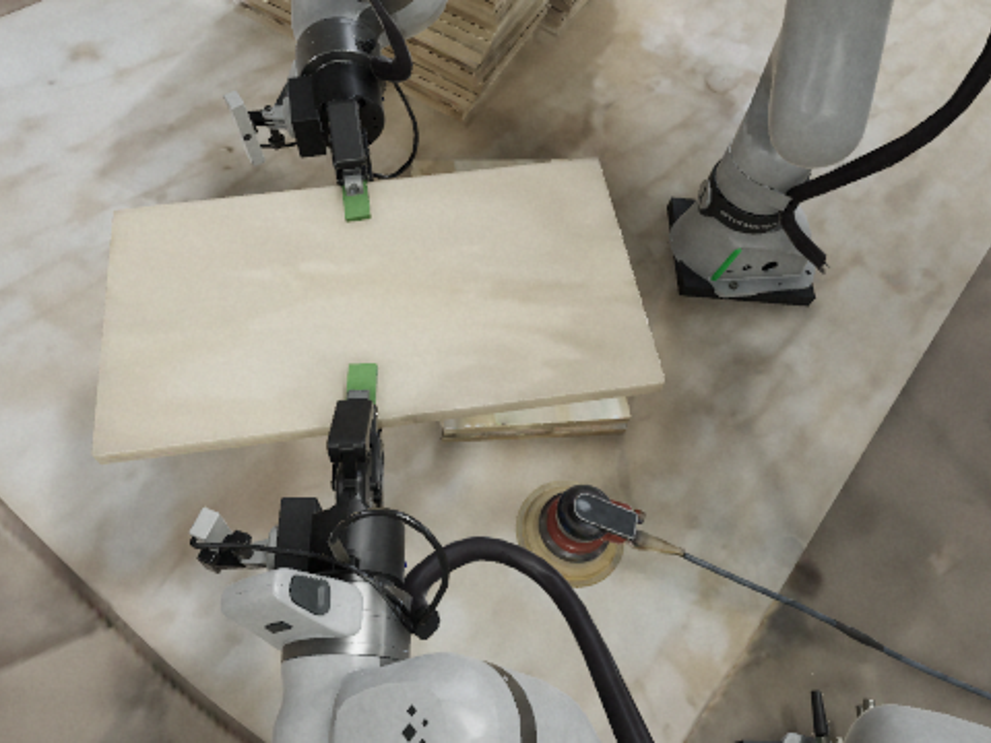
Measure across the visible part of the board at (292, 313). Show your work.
Physical size ≈ 45.0 cm
Edges: (101, 338), (631, 269)
Size in pixels = √((631 − 101)² + (338 − 269)²) = 534 px
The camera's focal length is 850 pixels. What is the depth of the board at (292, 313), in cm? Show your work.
Depth = focal length × physical size ÷ size in pixels = 850 × 45.0 ÷ 534 = 71.6 cm
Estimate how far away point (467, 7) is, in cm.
120.0
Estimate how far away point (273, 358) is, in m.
0.692
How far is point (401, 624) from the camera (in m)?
0.578
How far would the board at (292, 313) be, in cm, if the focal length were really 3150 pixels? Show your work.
Depth = focal length × physical size ÷ size in pixels = 3150 × 45.0 ÷ 534 = 265.4 cm
